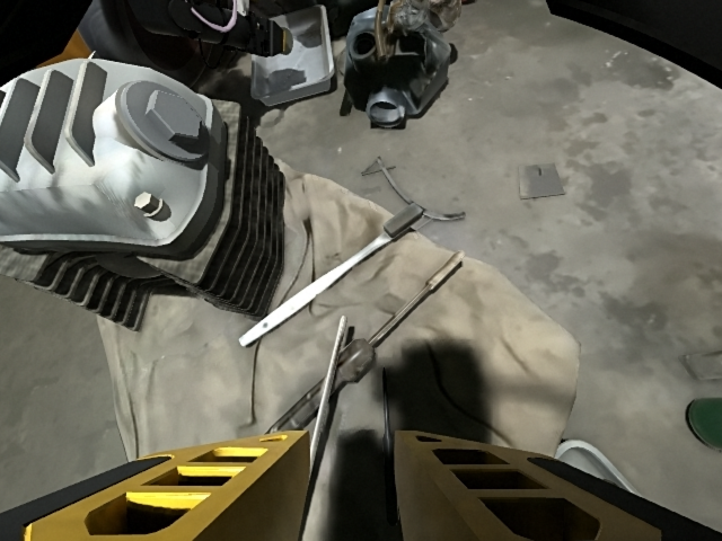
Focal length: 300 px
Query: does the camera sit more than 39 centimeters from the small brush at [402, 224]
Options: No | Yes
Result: No
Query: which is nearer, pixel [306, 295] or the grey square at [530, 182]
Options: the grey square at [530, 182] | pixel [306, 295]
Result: pixel [306, 295]
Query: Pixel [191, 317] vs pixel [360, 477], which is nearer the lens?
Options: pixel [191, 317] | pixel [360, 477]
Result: pixel [360, 477]
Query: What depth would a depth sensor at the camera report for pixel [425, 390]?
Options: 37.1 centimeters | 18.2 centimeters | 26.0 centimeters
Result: 18.2 centimeters
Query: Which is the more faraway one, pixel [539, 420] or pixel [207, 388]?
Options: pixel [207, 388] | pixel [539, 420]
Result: pixel [207, 388]
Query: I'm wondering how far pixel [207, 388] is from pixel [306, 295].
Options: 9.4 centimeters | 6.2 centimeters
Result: 9.4 centimeters
